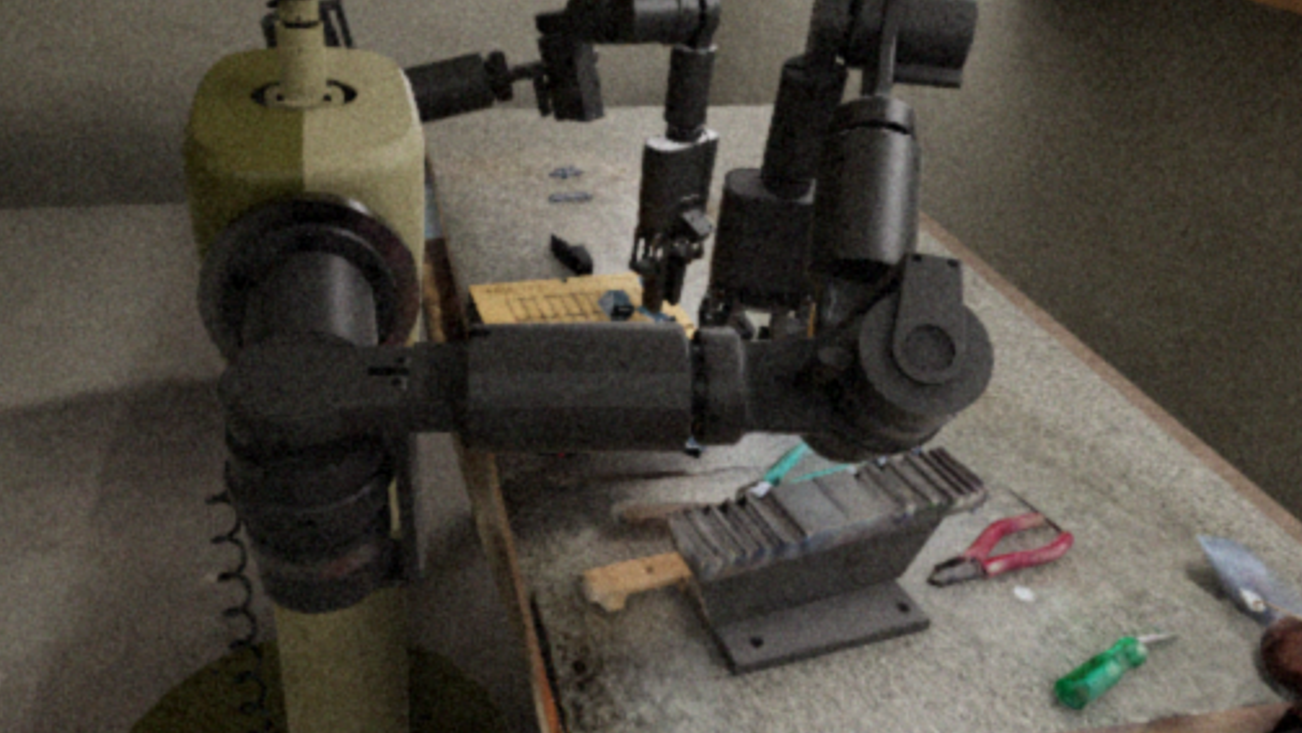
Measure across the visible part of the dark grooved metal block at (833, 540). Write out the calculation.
Actual size ~ 14.2 cm
Endpoints: (818, 477), (860, 647)
Size in the image = sqrt((860 - 818)**2 + (647 - 477)**2) = 175 px
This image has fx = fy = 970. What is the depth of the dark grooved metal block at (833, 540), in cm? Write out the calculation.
Depth = focal length * actual size / size in the image = 970 * 14.2 / 175 = 78.7 cm
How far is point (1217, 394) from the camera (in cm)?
154.2
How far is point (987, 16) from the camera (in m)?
2.031
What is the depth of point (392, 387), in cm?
52.5
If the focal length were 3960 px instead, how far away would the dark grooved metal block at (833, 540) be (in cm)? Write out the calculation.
Depth = focal length * actual size / size in the image = 3960 * 14.2 / 175 = 321.3 cm
